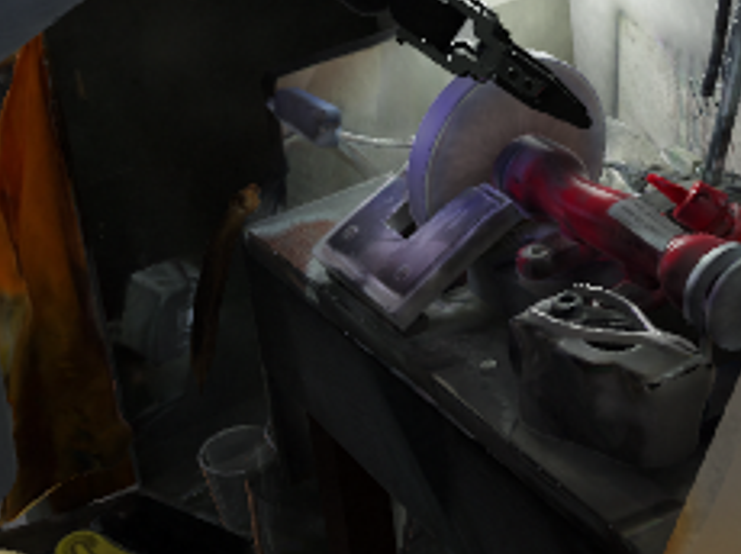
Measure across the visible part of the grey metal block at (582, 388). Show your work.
Real size ≈ 10.7 cm
Edge pixels: (512, 371), (699, 418)
Size in the image = √((699 - 512)² + (418 - 371)²) = 193 px
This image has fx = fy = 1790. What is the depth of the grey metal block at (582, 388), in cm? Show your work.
Depth = focal length · real size / size in the image = 1790 · 10.7 / 193 = 99.2 cm
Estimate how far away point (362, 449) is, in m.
1.18
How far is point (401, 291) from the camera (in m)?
1.08
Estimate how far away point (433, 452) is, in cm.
108.6
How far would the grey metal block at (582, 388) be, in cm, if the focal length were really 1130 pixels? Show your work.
Depth = focal length · real size / size in the image = 1130 · 10.7 / 193 = 62.6 cm
